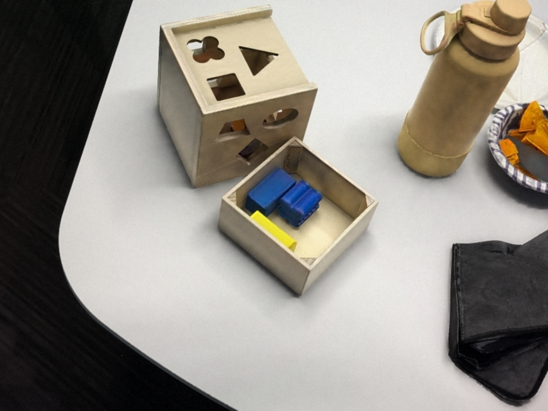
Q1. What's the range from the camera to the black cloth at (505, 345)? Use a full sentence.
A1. Measured from the camera, the black cloth at (505, 345) is 87.0cm away.

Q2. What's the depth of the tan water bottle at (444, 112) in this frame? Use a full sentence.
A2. In camera coordinates, the tan water bottle at (444, 112) has a depth of 93.0cm.

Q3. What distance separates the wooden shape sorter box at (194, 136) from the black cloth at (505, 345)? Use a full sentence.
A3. Taking depth into account, the wooden shape sorter box at (194, 136) and the black cloth at (505, 345) are 41.9cm apart.

